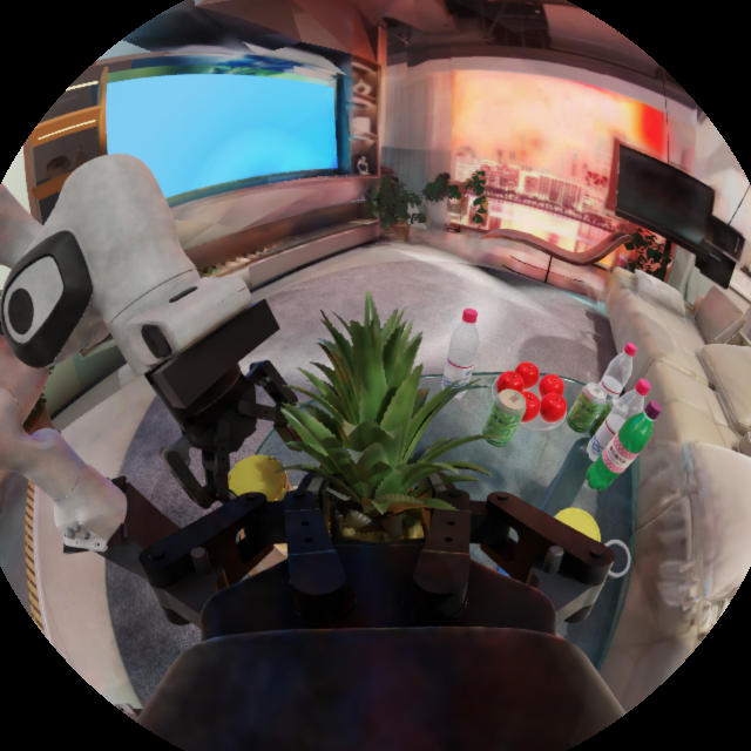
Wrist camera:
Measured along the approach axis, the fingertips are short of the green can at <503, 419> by three hundred sixty-one millimetres.
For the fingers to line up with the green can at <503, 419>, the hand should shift two hundred forty-four millimetres right.
